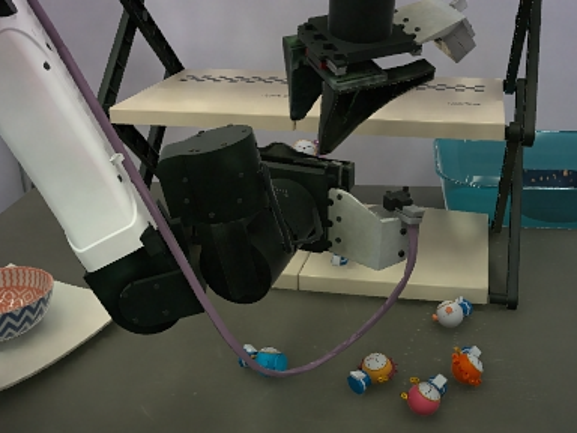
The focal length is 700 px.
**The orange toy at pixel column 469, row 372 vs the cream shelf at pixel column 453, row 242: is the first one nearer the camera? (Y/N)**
Y

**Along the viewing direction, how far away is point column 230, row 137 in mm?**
479 millimeters

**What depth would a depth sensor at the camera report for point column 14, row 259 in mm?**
990 millimeters

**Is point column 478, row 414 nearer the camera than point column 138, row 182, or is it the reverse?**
point column 138, row 182

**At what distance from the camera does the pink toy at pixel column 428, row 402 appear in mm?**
635 millimeters

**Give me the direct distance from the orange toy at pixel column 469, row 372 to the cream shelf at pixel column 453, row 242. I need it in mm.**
281 millimeters

